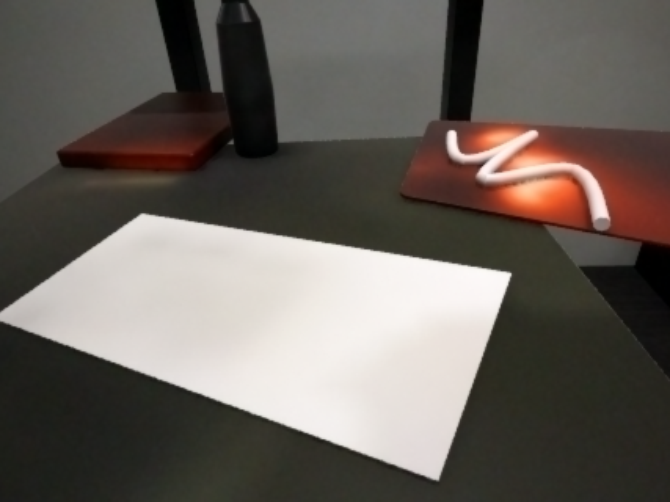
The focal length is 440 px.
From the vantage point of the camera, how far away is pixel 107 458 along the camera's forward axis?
0.170 meters

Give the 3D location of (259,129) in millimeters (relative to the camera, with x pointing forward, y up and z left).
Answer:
(427, 117, 72)

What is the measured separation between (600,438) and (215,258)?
22.3 cm

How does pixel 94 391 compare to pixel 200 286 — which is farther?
pixel 200 286

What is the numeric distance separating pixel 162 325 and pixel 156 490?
9.0 cm

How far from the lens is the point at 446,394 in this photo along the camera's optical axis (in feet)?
0.603

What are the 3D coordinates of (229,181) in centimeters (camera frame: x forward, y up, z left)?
(39.8, 6.2, 9.4)

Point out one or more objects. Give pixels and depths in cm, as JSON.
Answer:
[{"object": "paper sheet", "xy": [341, 377], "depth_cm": 19.5}, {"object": "black flask", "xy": [243, 27], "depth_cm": 38.3}, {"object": "red case", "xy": [179, 118], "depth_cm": 51.6}]

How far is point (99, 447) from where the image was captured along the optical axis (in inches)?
6.88

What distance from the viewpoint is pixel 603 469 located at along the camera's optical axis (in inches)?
6.09

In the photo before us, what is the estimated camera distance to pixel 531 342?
0.209 metres

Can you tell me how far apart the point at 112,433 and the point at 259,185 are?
24.4 centimetres

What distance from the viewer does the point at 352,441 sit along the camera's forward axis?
0.168 meters

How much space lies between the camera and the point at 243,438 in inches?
6.87

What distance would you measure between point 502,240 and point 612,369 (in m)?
0.113

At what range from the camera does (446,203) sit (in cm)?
33.0

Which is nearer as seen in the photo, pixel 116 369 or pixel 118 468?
pixel 118 468

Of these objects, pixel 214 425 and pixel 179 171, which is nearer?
pixel 214 425
